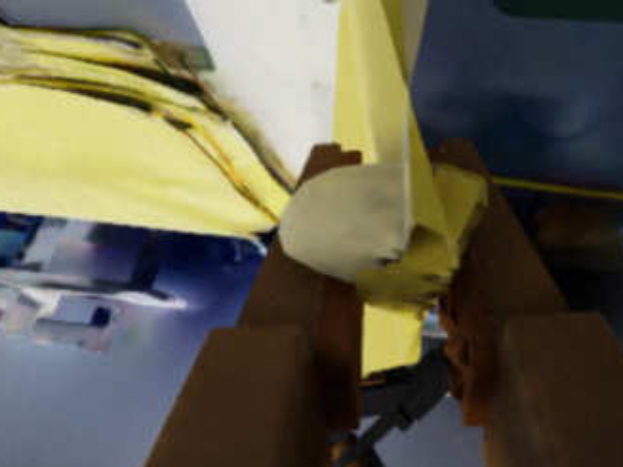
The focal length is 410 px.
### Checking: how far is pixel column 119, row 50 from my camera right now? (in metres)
0.286 m

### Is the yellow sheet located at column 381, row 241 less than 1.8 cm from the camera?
no

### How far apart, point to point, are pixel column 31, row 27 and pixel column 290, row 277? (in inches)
13.3 in

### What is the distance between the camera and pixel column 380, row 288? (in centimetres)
3.8 cm

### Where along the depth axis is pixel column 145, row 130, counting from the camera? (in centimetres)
34.9 cm

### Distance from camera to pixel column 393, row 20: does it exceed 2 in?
no

